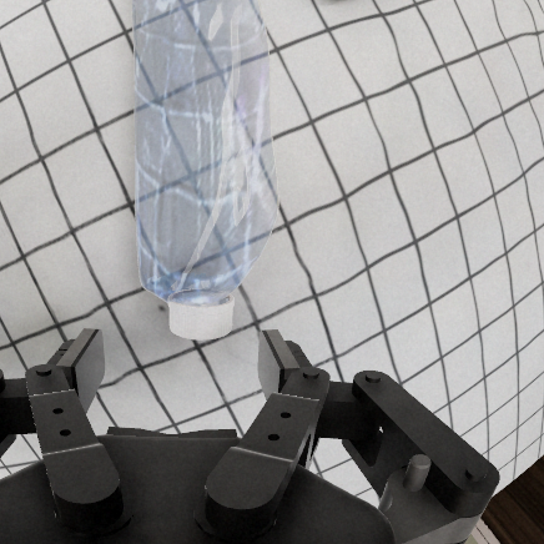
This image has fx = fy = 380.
Estimate the true distance between the clear plastic bottle at (201, 161) and point (483, 126).
[A] 0.678 m
[B] 0.204 m
[C] 0.372 m
B

How far does the clear plastic bottle at (201, 161) lie from the point of view of this shot?
[A] 0.318 m
[B] 0.163 m
B

How far from the camera would you say point (189, 343) is?
[A] 0.226 m
[B] 0.117 m
A

From this vantage point, how far off is point (50, 321)?
[A] 0.116 m
[B] 0.645 m
[C] 0.365 m
[D] 0.206 m
D

How big is the depth gap between point (458, 263) and point (49, 291)?
[A] 0.048 m
[B] 0.031 m
A

point (64, 175) further from lens than point (535, 151)
[A] Yes
[B] No
B

What's the camera's distance to point (483, 126)?
[A] 0.155 m
[B] 0.232 m
B

